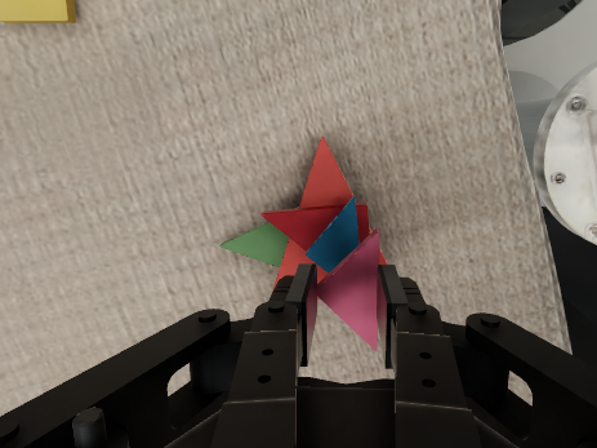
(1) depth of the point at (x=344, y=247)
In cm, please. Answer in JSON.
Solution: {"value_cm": 18.4}
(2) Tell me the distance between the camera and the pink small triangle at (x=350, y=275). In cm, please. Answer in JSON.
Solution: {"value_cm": 15.5}
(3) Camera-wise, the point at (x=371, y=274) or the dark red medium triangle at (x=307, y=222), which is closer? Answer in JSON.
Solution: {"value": "point at (x=371, y=274)"}
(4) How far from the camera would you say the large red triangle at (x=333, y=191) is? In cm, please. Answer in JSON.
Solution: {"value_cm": 18.9}
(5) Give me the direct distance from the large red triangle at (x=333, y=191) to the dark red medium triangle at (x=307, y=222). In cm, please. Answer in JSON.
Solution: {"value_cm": 1.9}
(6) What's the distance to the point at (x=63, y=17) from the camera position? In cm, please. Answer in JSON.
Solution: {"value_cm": 19.1}
